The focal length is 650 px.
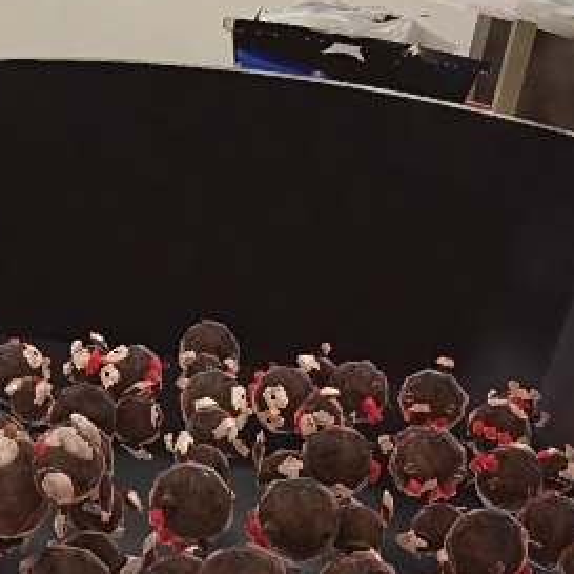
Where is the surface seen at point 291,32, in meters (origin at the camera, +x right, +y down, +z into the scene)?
(-0.008, -0.376, 0.918)

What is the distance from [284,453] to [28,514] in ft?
0.255

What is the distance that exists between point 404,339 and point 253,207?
3.14 inches

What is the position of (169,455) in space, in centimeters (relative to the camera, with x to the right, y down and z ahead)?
(-3.9, 5.2, 20.3)

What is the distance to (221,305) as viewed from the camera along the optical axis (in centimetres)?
25.8

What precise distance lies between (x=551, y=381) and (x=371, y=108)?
0.126 m

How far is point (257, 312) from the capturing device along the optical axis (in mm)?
258

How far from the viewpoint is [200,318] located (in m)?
0.253

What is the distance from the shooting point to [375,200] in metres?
0.242

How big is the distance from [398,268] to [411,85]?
0.776m

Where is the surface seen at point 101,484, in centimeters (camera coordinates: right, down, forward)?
(-4.1, 4.0, 13.2)

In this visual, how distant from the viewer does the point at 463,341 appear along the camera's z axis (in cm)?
25.4

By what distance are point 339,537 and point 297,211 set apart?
0.129 meters

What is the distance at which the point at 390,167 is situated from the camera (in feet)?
0.779

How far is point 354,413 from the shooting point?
213 mm

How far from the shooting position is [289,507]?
149 mm

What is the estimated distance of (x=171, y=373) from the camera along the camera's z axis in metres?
0.252

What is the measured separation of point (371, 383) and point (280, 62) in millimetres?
825
